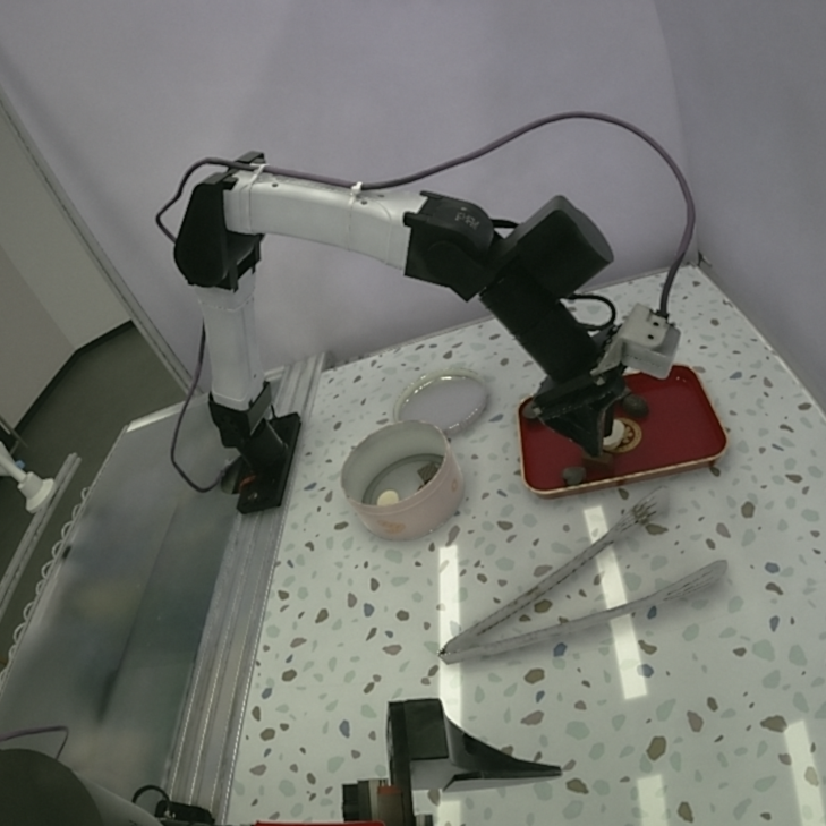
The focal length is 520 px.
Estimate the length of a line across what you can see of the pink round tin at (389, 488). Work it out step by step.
Real span ≈ 12.8 cm
Edge pixels: (352, 507), (454, 456)
Span in the image = √((454 − 352)² + (507 − 456)²) = 114 px
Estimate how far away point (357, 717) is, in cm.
44.8
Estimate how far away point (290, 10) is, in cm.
57.6
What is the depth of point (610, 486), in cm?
51.3
